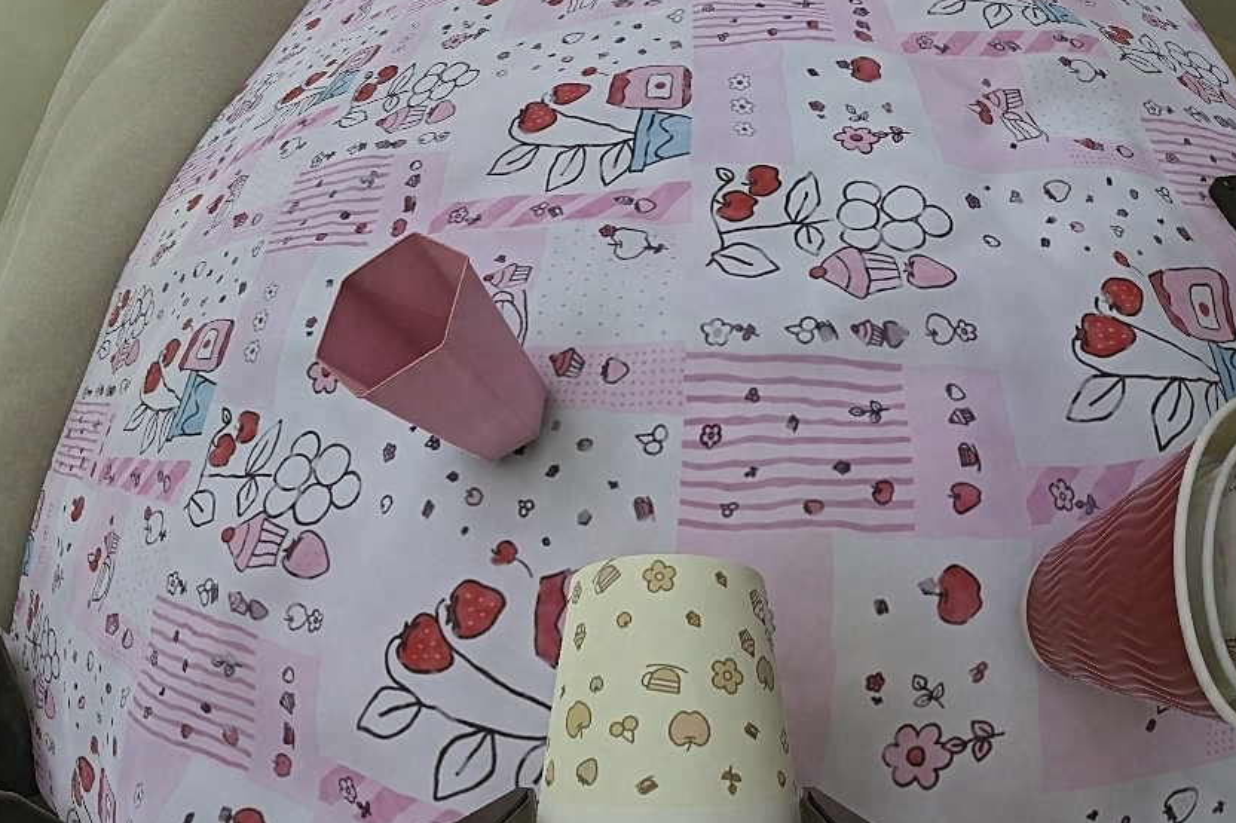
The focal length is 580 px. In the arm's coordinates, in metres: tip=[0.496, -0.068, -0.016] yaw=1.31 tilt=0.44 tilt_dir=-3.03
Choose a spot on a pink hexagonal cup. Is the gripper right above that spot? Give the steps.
Pink hexagonal cup: at (447, 342)
Spot straight below the gripper: (684, 797)
Gap right in the picture ≈ -0.073 m
Gap up in the picture ≈ 0.141 m
Picture right, in the arm's axes = (cos(yaw), sin(yaw)) = (cos(1.31), sin(1.31)) = (0.258, 0.966)
Picture up, in the arm's axes = (-sin(yaw), cos(yaw)) = (-0.966, 0.258)
Move = gap right × picture right + gap up × picture up = -0.073 × (0.258, 0.966) + 0.141 × (-0.966, 0.258) = (-0.155, -0.034) m
Target = tip + move = (0.496, -0.068) + (-0.155, -0.034) = (0.341, -0.102) m
Length of the move = √((-0.155)² + (-0.034)²) = 0.159 m
Lined up (within 0.02 m)? 0.159 ≥ 0.02, so no
